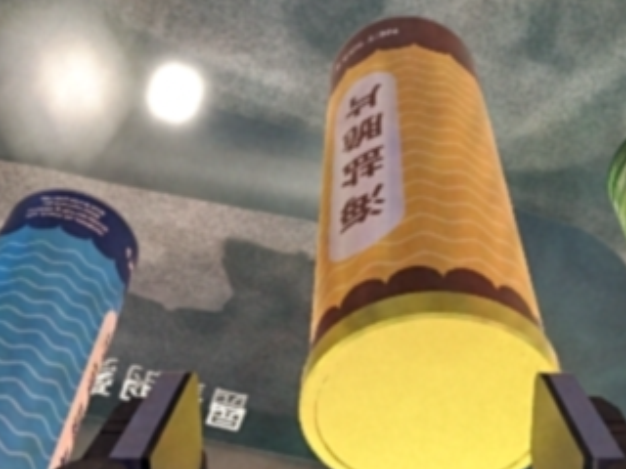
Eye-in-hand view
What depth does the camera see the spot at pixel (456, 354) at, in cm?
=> 20 cm.
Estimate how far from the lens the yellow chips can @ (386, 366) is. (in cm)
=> 21 cm.
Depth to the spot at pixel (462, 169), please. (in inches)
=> 10 in.
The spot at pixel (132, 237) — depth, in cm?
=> 43 cm.
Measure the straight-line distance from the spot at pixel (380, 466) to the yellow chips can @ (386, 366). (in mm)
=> 39 mm.
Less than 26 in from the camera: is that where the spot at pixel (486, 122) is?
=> Yes.
